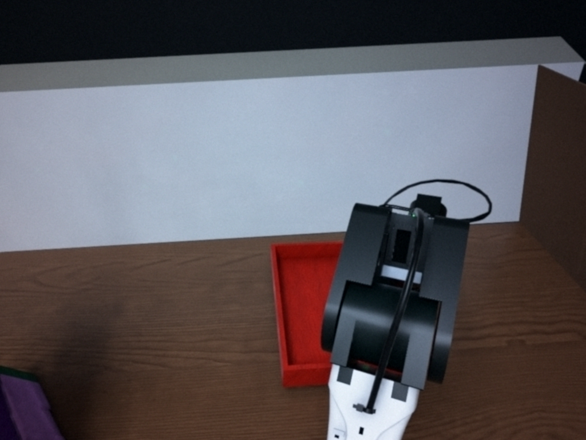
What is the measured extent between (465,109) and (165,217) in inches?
26.56

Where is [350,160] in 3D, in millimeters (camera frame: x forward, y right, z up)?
(889, 121, 125)

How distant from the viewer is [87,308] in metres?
0.811

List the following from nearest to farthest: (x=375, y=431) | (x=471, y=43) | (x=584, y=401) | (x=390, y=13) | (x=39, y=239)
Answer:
(x=375, y=431)
(x=584, y=401)
(x=471, y=43)
(x=39, y=239)
(x=390, y=13)

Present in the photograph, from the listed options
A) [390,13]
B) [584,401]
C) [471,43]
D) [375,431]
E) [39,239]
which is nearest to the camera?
[375,431]

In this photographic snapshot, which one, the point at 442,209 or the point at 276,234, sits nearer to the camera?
the point at 442,209

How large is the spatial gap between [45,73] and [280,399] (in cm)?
74.4

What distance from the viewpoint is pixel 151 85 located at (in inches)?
30.84

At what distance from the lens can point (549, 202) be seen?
2.807ft

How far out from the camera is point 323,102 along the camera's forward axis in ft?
2.681

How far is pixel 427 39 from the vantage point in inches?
54.99

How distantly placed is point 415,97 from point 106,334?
726 mm

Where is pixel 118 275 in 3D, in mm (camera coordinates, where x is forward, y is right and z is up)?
(889, -368, -116)

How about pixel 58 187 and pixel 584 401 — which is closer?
pixel 584 401

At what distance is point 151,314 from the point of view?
79.1cm

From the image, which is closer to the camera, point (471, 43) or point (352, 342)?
point (352, 342)

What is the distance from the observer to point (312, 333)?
717 mm

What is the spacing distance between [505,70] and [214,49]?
3.027 ft

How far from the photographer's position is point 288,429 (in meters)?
0.595

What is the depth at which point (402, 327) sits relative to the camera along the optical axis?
0.297 meters

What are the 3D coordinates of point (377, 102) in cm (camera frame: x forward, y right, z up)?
(82.3, 16.6, 22.8)

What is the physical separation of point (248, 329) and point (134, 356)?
0.642 ft

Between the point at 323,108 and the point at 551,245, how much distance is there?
0.554m
